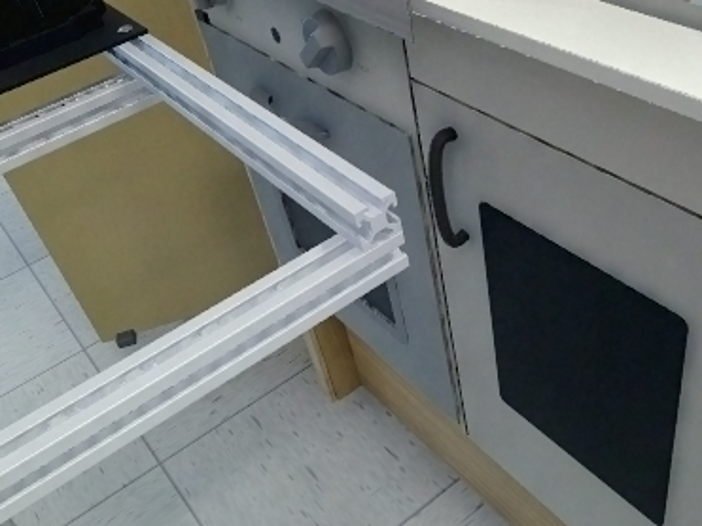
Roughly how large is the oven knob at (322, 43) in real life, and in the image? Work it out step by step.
Physical size ~ 4.3 cm
Edge pixels: (312, 13), (333, 75)
Size in pixels = sqrt((333 - 312)**2 + (75 - 13)**2) = 65 px
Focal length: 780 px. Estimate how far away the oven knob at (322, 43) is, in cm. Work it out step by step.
Distance = focal length * physical size / size in pixels = 780 * 4.3 / 65 = 51.6 cm
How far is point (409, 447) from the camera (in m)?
1.037
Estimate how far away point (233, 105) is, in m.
0.394
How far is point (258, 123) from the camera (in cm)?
37.7
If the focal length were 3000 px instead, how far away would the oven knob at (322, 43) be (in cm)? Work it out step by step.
Distance = focal length * physical size / size in pixels = 3000 * 4.3 / 65 = 198.5 cm
